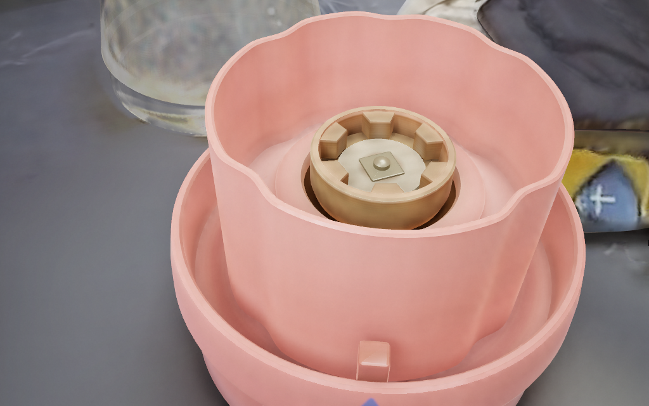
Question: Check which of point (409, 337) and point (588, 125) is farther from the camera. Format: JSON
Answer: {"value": "point (588, 125)"}

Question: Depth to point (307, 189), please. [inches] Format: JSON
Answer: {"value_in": 7.0}

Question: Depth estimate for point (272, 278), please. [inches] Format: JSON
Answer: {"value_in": 6.1}

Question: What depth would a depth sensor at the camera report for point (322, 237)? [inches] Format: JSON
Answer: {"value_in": 5.3}

